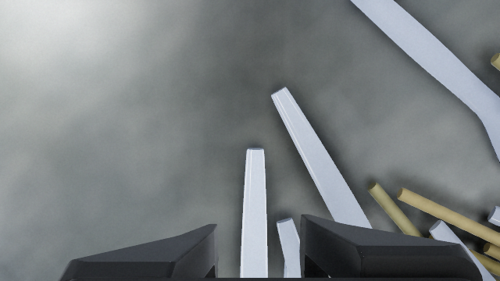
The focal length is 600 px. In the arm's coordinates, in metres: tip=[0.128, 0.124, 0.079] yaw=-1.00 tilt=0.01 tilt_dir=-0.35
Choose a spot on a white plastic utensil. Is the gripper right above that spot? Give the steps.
White plastic utensil: pixel (303, 139)
Going straight down, the gripper lands at: (256, 183)
Error right in the picture ~ 0.017 m
Error up in the picture ~ 0.017 m
Picture right, in the arm's axes = (cos(yaw), sin(yaw)) = (cos(-1.00), sin(-1.00)) = (0.540, -0.841)
Picture up, in the arm's axes = (-sin(yaw), cos(yaw)) = (0.841, 0.540)
Move = error right * picture right + error up * picture up = 0.017 * (0.540, -0.841) + 0.017 * (0.841, 0.540) = (0.023, -0.005) m
New position = tip + move = (0.128, 0.124) + (0.023, -0.005) = (0.151, 0.119) m
Length of the move = sqrt(0.023**2 + (-0.005)**2) = 0.024 m
Lined up (within 0.02 m)? 0.024 >= 0.02, so no
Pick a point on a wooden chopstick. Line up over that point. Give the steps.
Wooden chopstick: pixel (416, 200)
Going straight down, the gripper lands at: (256, 183)
Error right in the picture ~ 0.058 m
Error up in the picture ~ -0.005 m
Picture right, in the arm's axes = (cos(yaw), sin(yaw)) = (cos(-1.00), sin(-1.00)) = (0.540, -0.841)
Picture up, in the arm's axes = (-sin(yaw), cos(yaw)) = (0.841, 0.540)
Move = error right * picture right + error up * picture up = 0.058 * (0.540, -0.841) + (-0.005) * (0.841, 0.540) = (0.027, -0.051) m
New position = tip + move = (0.128, 0.124) + (0.027, -0.051) = (0.155, 0.073) m
Length of the move = sqrt(0.027**2 + (-0.051)**2) = 0.058 m
Lined up before the move (within 0.02 m)? 0.058 >= 0.02, so no
